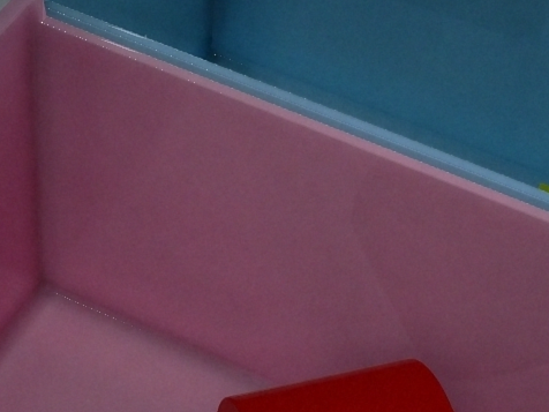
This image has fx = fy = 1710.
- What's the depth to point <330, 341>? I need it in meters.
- around 0.303 m
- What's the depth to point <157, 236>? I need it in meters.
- around 0.305 m
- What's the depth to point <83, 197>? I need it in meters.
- around 0.308 m
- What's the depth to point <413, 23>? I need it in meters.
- around 0.347 m
